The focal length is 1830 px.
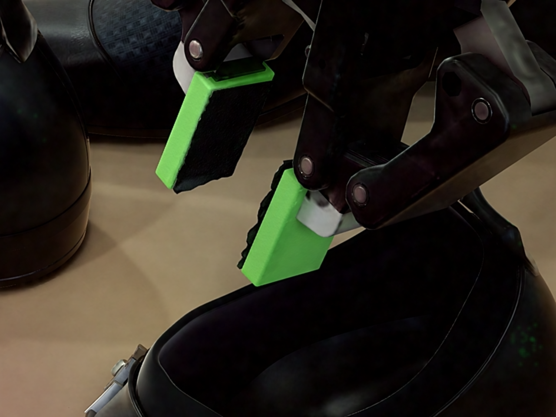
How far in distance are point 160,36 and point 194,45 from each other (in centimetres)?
21.6

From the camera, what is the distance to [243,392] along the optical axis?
0.545 meters

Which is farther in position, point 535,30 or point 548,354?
point 535,30

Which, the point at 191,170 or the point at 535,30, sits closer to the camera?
the point at 191,170

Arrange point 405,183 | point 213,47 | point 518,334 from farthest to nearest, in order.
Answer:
point 518,334 > point 213,47 > point 405,183

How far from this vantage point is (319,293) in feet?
1.758

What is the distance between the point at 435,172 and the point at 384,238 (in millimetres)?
111

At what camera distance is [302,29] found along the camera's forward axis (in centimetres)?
67.5

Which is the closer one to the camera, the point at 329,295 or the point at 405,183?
the point at 405,183

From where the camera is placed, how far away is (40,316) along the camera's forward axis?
63.5 centimetres

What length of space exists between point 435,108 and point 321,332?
0.501ft

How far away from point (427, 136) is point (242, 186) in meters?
0.274

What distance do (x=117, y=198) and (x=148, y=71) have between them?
0.049 m

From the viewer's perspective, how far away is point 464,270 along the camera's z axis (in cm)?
54.7

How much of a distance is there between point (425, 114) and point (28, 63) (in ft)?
0.571

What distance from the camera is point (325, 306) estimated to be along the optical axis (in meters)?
0.542

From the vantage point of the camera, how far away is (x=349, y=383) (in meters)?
0.548

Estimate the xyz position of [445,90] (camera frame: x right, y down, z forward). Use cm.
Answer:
(3.7, -2.6, 40.6)

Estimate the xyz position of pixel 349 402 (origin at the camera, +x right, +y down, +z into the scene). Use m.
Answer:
(0.021, 0.058, 0.546)

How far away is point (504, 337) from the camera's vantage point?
0.493m

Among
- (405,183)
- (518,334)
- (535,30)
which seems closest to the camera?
(405,183)

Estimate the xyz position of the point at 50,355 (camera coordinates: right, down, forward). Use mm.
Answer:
(-77, 50, 620)

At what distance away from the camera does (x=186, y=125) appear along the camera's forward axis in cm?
48.2
